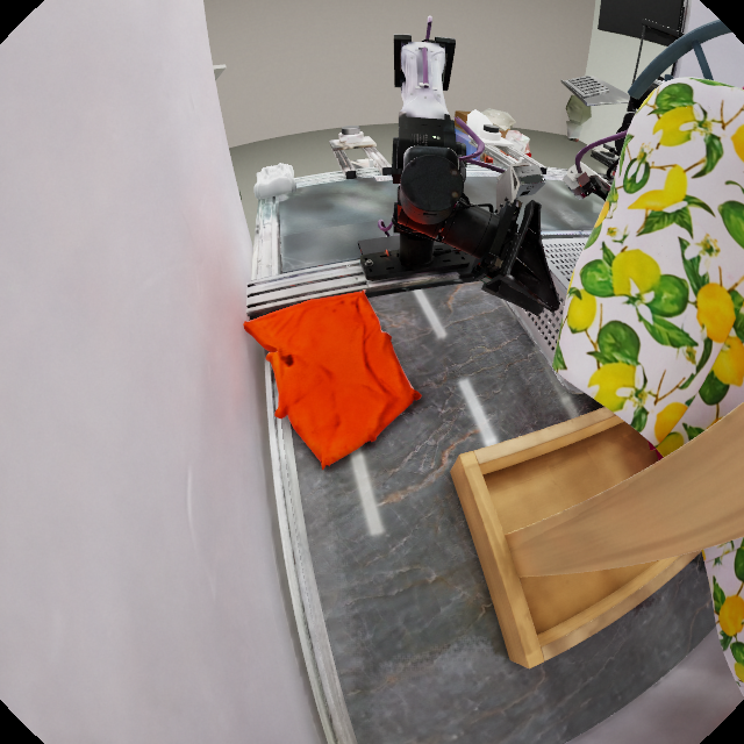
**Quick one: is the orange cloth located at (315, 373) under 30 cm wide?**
yep

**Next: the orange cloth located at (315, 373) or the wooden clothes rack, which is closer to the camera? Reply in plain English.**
Should be the wooden clothes rack.

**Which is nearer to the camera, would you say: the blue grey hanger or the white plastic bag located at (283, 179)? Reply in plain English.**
The blue grey hanger, it seems.

